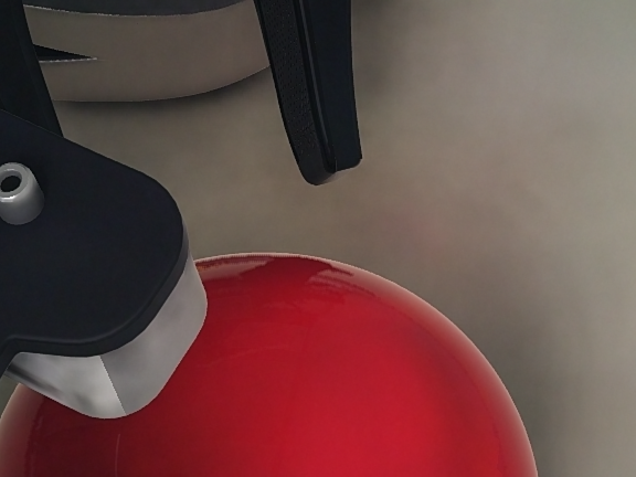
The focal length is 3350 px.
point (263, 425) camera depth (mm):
512
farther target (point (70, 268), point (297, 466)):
point (297, 466)
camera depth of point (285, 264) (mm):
542
